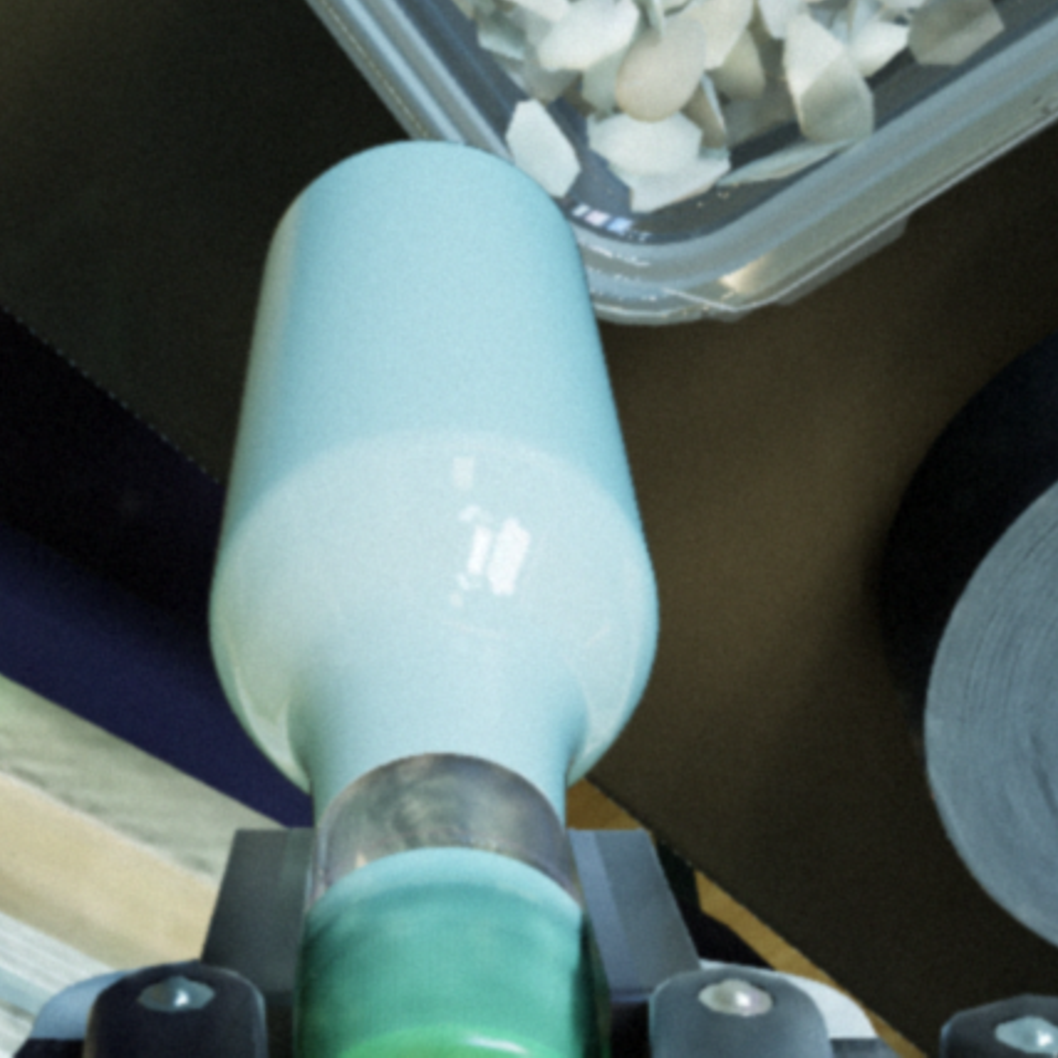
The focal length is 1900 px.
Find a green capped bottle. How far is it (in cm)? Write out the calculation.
Pixel: (427, 350)
Opposite edges: (220, 529), (643, 521)
Size in pixels = sqrt((643 - 220)^2 + (529 - 521)^2) = 423 px
True size ≈ 4.4 cm
Distance from the camera = focal length * true size / size in pixels = 1900 * 4.4 / 423 = 19.8 cm
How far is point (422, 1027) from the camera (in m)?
0.14
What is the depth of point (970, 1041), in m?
0.12
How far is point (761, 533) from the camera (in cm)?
42.8
